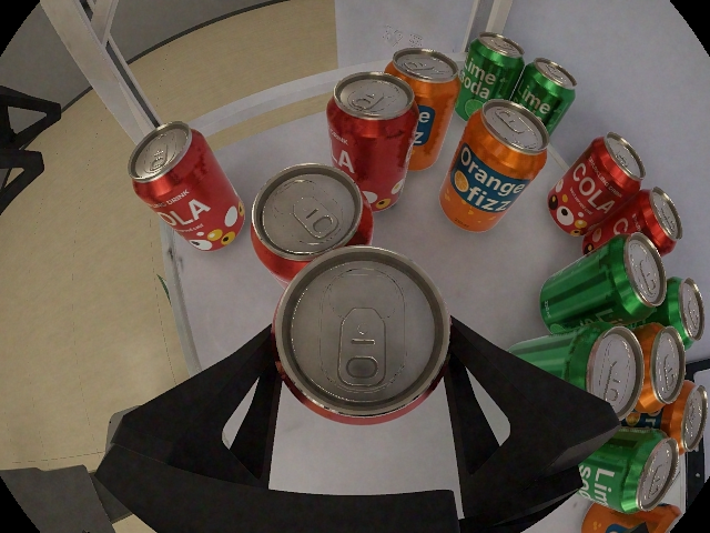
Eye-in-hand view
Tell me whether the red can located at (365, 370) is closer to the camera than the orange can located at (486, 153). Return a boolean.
True
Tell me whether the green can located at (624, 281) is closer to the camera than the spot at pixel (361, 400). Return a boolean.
False
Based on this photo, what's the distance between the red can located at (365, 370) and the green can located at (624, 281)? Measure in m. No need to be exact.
It's about 0.18 m.
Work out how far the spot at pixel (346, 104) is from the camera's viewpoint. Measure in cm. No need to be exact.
16 cm, roughly.
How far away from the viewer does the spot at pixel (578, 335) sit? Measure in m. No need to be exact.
Maybe 0.12 m.
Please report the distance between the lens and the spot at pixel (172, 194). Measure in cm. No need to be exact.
Close to 16 cm.
